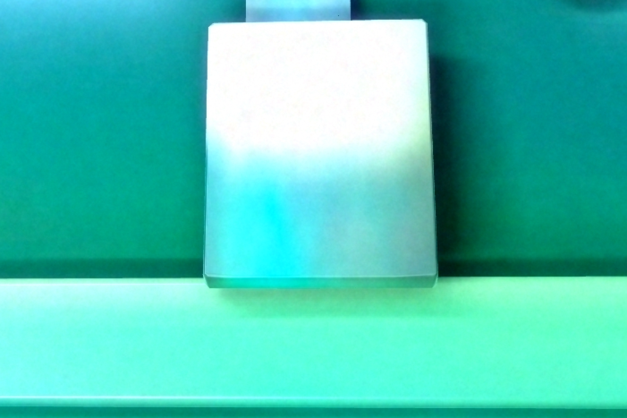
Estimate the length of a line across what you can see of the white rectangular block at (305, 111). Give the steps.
Physical size: about 6.9 cm
Edge pixels: (206, 111), (430, 111)
Apparent size = 430 - 206 = 224 px
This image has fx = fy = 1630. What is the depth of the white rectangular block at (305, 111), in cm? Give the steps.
Distance = focal length * physical size / apparent size = 1630 * 6.9 / 224 = 50.2 cm
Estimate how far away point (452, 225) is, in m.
0.508
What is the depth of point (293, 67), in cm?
51.1
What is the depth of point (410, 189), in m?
0.490
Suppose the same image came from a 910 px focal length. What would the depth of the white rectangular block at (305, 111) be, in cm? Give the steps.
Distance = focal length * physical size / apparent size = 910 * 6.9 / 224 = 28.0 cm
